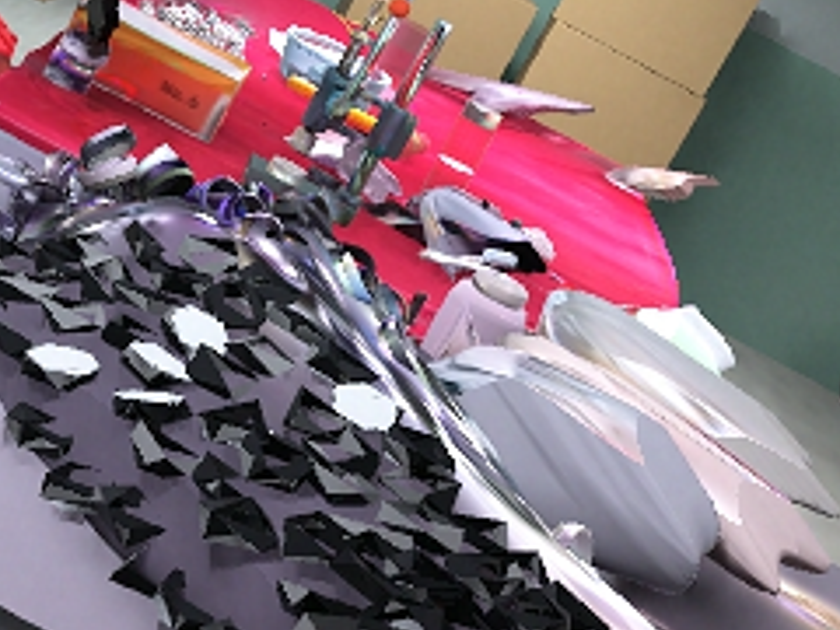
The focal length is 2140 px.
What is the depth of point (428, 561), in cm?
186.6
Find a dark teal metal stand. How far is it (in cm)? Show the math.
Location: (334, 96)
Endpoints: (325, 75), (416, 128)
Span in pixels = sqrt((416 - 325)**2 + (128 - 75)**2) = 105 px
True span ~ 16.2 cm
Distance from the camera = focal length * true span / span in pixels = 2140 * 16.2 / 105 = 330.2 cm
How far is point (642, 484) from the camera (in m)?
2.22
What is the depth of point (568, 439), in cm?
228.0
